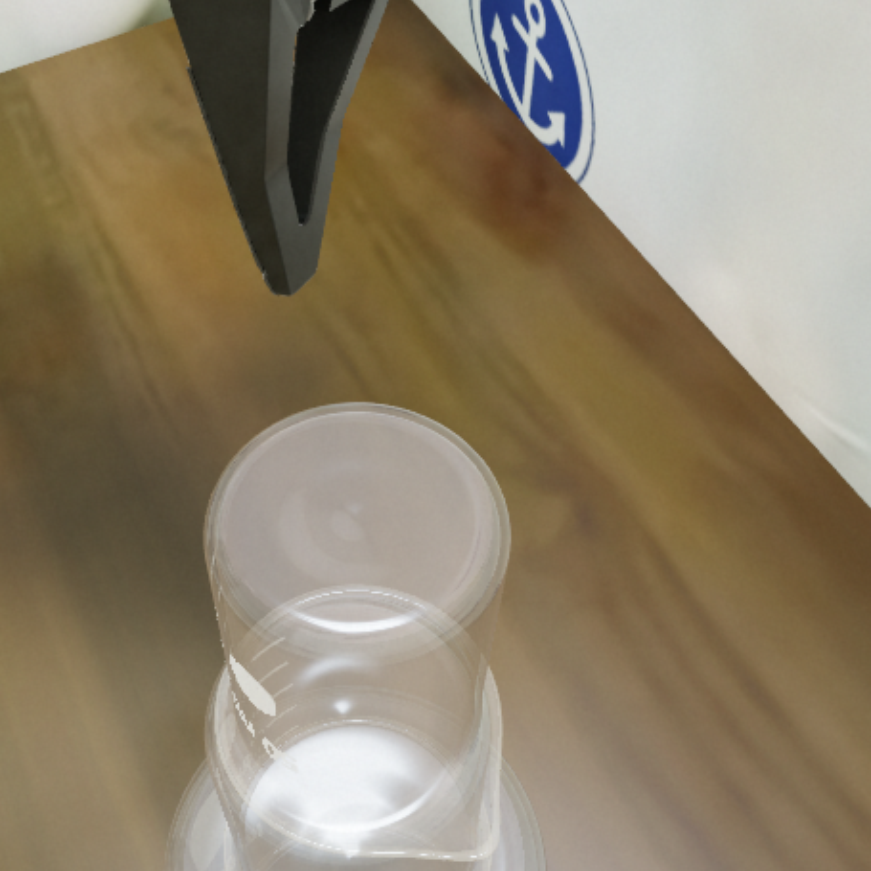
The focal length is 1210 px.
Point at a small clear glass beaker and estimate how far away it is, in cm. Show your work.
Location: (328, 605)
Endpoints: (218, 624), (493, 634)
Span in the image = √((493 − 218)² + (634 − 624)²) = 275 px
Physical span ≈ 3.7 cm
Distance = focal length × physical span ÷ span in the image = 1210 × 3.7 ÷ 275 = 16.3 cm
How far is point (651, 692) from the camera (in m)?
0.420
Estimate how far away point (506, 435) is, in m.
0.487
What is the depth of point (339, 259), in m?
0.549
